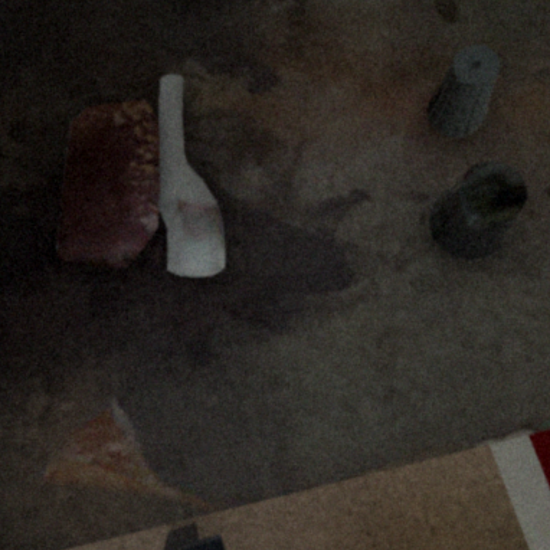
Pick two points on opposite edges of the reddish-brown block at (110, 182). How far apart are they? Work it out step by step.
Actual size ≈ 6.1 cm
Edge pixels: (63, 180), (159, 186)
Size in the image = √((159 - 63)² + (186 - 180)²) = 96 px
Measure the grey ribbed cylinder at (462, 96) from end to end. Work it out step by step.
Actual size ≈ 5.3 cm
Edge pixels: (443, 135), (487, 47)
Size in the image = √((487 - 443)² + (135 - 47)²) = 98 px
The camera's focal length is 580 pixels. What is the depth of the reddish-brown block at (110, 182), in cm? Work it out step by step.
Distance from the camera = focal length · actual size / size in the image = 580 · 6.1 / 96 = 36.9 cm
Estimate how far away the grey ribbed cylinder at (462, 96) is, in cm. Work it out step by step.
Distance from the camera = focal length · actual size / size in the image = 580 · 5.3 / 98 = 31.4 cm
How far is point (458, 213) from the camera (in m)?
0.299
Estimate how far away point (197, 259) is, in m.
0.336
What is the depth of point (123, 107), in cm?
36.4
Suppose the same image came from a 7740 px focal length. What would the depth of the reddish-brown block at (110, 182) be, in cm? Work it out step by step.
Distance from the camera = focal length · actual size / size in the image = 7740 · 6.1 / 96 = 491.8 cm
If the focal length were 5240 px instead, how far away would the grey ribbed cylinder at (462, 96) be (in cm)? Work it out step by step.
Distance from the camera = focal length · actual size / size in the image = 5240 · 5.3 / 98 = 283.4 cm
